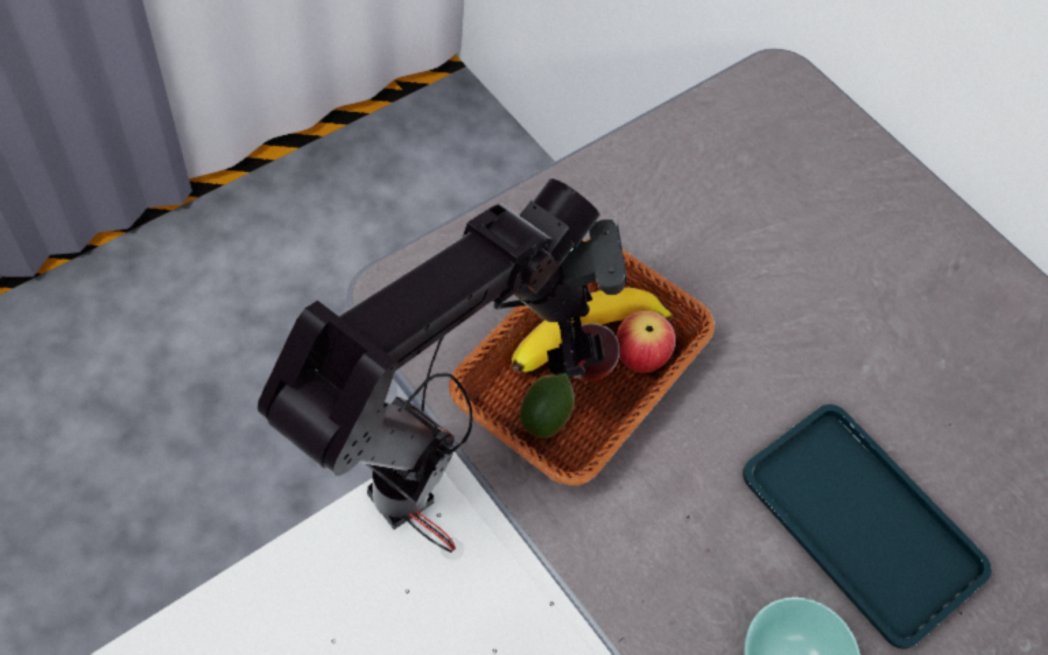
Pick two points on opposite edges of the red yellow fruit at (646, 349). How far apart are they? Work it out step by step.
Physical span ≈ 7.2 cm
Edges: (646, 311), (646, 372)
Apparent span = 372 - 311 = 61 px
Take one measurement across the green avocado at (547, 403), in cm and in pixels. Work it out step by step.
Physical span ≈ 7.1 cm
Edges: (547, 375), (547, 438)
Apparent span = 438 - 375 = 63 px
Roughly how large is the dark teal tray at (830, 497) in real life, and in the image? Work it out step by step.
Physical span ≈ 26.4 cm
Edges: (787, 432), (950, 613)
Apparent span = √((950 - 787)² + (613 - 432)²) = 244 px
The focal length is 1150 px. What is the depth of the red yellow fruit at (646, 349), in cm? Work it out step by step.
Distance from the camera = focal length × physical span / apparent span = 1150 × 7.2 / 61 = 135.7 cm
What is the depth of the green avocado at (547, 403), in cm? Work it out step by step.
Distance from the camera = focal length × physical span / apparent span = 1150 × 7.1 / 63 = 129.6 cm
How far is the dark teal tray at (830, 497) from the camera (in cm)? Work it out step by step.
Distance from the camera = focal length × physical span / apparent span = 1150 × 26.4 / 244 = 124.4 cm
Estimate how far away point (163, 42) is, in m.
2.05
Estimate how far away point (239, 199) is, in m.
2.40
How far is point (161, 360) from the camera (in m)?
2.19
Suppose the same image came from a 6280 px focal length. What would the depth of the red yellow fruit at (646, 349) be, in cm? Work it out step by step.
Distance from the camera = focal length × physical span / apparent span = 6280 × 7.2 / 61 = 741.2 cm
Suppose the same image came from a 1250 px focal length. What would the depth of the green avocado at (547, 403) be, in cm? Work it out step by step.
Distance from the camera = focal length × physical span / apparent span = 1250 × 7.1 / 63 = 140.9 cm
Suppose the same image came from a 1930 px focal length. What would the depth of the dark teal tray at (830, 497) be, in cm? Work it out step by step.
Distance from the camera = focal length × physical span / apparent span = 1930 × 26.4 / 244 = 208.8 cm
